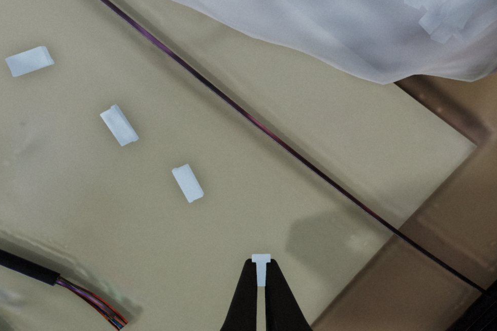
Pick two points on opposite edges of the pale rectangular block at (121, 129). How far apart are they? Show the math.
Physical size: about 1.3 cm
Edges: (108, 109), (130, 142)
Size in the image = sqrt((130 - 108)^2 + (142 - 109)^2) = 40 px
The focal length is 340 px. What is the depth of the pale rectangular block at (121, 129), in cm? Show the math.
Depth = focal length * physical size / size in the image = 340 * 1.3 / 40 = 11.1 cm
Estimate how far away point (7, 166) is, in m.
0.128
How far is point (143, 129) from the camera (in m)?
0.124
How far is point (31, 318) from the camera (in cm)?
15.1
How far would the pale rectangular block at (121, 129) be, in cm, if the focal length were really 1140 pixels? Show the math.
Depth = focal length * physical size / size in the image = 1140 * 1.3 / 40 = 37.0 cm
